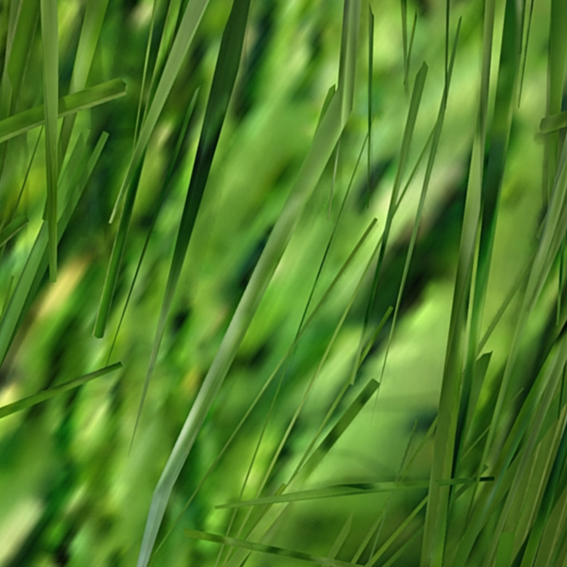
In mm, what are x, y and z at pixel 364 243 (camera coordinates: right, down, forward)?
(29, -14, 310)

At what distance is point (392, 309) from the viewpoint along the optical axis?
0.304 m

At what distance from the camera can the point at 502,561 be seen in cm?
29.7

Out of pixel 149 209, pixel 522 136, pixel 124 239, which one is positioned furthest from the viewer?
pixel 522 136

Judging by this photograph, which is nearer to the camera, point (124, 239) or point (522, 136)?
point (124, 239)

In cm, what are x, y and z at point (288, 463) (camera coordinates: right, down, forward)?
(0.2, 6.8, 32.9)

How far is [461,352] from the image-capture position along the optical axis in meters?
0.280

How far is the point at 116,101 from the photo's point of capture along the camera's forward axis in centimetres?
26.6

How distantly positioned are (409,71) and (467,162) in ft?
0.130

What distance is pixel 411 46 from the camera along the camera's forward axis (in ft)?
1.009

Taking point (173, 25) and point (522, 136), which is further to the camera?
point (522, 136)

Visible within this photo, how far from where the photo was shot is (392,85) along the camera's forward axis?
31.4 cm

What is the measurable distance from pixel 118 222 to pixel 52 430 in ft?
0.249

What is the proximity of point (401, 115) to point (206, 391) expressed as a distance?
0.120 metres

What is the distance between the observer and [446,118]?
1.015ft

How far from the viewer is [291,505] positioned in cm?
33.2

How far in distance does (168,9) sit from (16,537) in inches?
7.28

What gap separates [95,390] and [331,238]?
97 mm

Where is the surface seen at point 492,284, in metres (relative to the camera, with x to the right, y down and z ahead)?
(0.071, 0.001, 0.298)

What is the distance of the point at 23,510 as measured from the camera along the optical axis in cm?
29.5

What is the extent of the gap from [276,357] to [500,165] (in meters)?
0.105

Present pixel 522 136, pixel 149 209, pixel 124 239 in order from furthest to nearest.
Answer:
pixel 522 136
pixel 149 209
pixel 124 239
